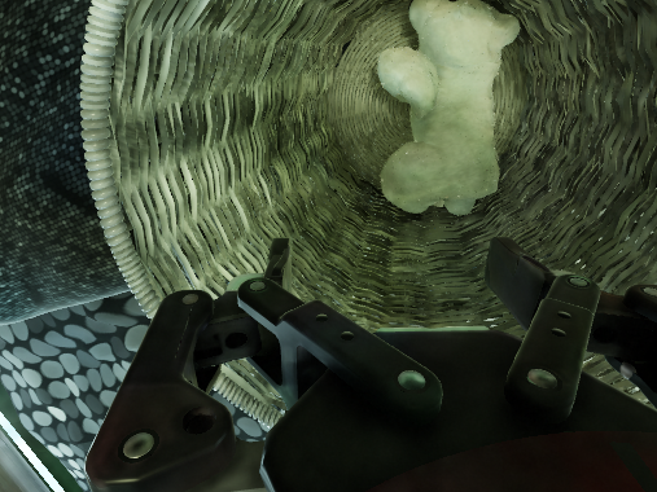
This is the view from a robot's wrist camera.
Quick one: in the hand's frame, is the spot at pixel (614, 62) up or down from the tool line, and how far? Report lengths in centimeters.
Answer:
Up: 7.5 centimeters.
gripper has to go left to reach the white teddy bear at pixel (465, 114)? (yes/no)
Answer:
No.
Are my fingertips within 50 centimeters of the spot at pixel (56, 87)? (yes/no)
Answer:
Yes.
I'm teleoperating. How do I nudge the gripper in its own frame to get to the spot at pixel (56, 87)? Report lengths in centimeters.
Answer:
Left: 25.9 centimeters, up: 5.6 centimeters, forward: 21.9 centimeters.
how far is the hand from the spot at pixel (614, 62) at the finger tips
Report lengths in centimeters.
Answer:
17.2 centimeters.
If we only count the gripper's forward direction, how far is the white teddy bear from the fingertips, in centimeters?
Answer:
15.6 centimeters.
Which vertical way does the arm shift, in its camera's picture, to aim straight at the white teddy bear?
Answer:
Up.
